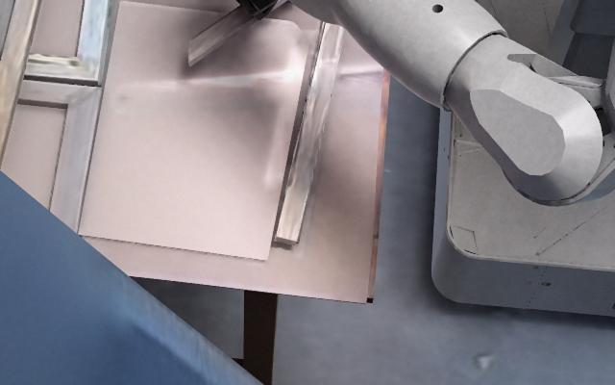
the mitred offcut at <215, 32> z-depth: 6.1 ft
closer: pixel <598, 202> or the stacked light strips at <322, 84>: The stacked light strips at <322, 84>
distance from camera to the pinkish-beige panel at <182, 175>: 6.0 ft
